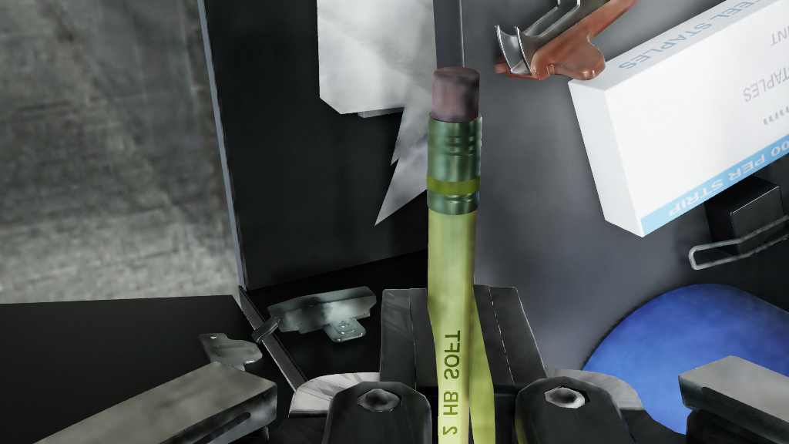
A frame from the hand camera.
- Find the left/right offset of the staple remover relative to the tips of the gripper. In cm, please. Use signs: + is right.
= +3.5
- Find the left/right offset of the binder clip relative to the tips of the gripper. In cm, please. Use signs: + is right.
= +11.9
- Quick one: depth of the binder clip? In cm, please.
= 32.3
